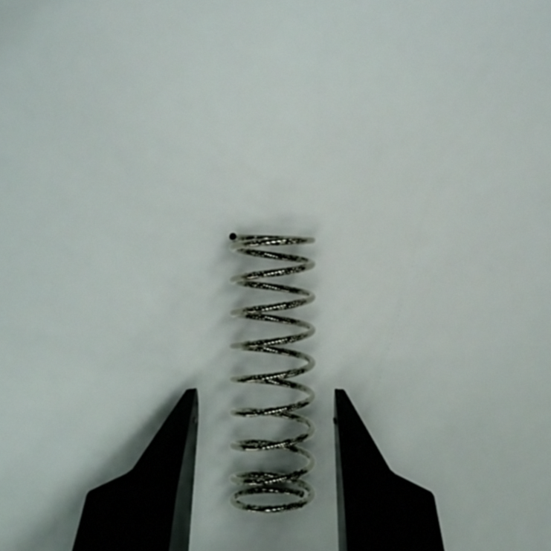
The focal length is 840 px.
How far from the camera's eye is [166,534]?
113mm

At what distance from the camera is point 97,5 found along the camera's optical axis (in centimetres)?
15.9

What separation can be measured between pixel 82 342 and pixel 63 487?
27 mm

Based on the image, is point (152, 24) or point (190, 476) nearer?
point (190, 476)

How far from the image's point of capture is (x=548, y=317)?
0.171 m

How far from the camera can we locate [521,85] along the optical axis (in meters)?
0.169

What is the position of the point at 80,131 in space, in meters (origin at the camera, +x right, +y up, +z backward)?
(-0.037, 0.027, -0.159)

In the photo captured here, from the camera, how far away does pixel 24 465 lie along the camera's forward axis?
159 mm

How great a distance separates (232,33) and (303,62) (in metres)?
0.015

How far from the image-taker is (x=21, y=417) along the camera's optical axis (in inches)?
6.26

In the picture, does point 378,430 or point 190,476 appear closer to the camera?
point 190,476

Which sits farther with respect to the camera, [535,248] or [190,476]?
[535,248]

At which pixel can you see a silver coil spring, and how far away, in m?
(244, 313), 0.150 m

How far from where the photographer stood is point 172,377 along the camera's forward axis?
0.532ft

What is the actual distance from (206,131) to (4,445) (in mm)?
70

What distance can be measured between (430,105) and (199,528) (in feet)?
0.308

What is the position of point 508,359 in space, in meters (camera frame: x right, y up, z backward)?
(0.047, -0.017, -0.170)

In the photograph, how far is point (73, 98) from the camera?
15.9 centimetres
